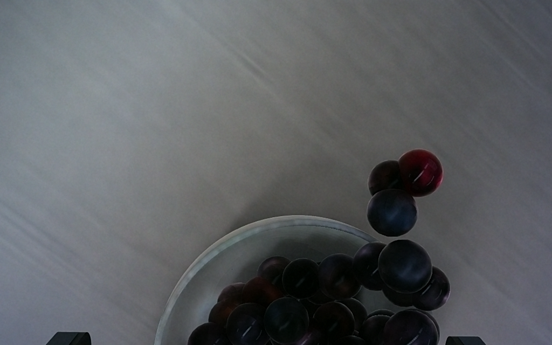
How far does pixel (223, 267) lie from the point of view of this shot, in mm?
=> 276 mm, roughly.
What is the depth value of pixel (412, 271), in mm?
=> That's 202 mm.
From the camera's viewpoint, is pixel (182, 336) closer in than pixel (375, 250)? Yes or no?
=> No
